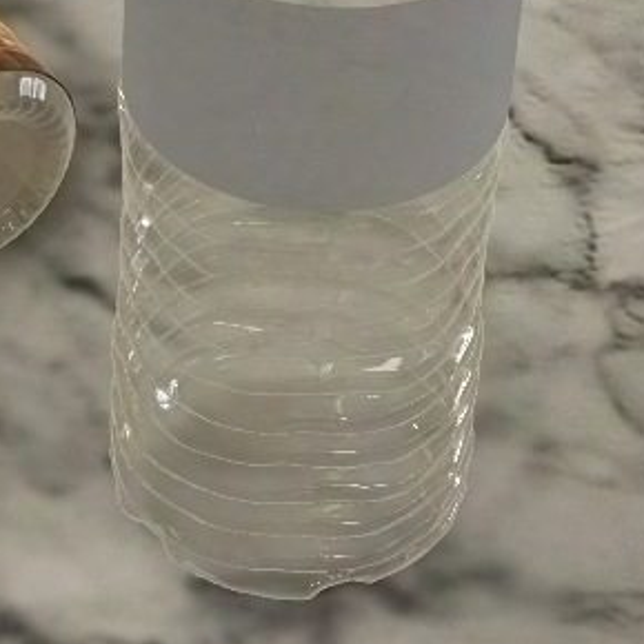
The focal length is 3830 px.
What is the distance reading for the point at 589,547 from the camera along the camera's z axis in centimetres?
67.9

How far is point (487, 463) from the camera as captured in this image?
692 millimetres

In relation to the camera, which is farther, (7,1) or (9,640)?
(7,1)

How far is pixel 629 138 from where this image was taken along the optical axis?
2.491 ft

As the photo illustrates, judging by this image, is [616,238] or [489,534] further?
[616,238]

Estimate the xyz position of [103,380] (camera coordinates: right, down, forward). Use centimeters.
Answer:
(-4.0, 1.1, 70.2)

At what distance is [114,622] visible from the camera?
0.659m

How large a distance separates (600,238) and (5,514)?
13.5 centimetres

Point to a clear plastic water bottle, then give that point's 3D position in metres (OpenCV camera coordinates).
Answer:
[269,69], at (-0.008, -0.038, 0.578)

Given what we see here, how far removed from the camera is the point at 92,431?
0.692 metres

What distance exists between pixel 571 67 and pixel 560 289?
0.217 ft

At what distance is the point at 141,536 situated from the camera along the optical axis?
26.55 inches

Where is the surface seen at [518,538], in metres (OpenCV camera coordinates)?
(0.035, 0.038, 0.679)

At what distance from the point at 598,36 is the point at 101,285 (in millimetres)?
127

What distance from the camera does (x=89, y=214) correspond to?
2.409 ft

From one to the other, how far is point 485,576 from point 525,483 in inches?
0.96

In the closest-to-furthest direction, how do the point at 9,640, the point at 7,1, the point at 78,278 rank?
the point at 9,640, the point at 78,278, the point at 7,1

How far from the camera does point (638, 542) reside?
680mm
